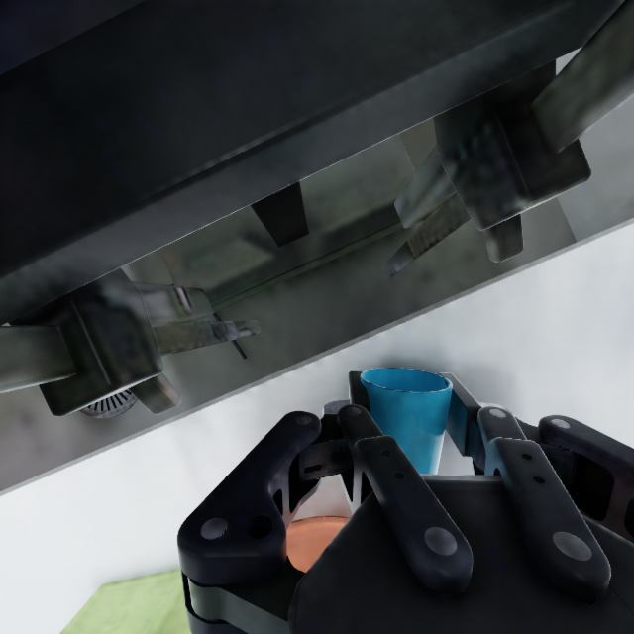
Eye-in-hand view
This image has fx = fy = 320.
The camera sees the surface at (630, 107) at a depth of 58.1 cm.
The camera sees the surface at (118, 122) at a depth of 7.0 cm.
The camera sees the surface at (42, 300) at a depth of 9.2 cm.
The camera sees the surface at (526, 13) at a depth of 6.7 cm.
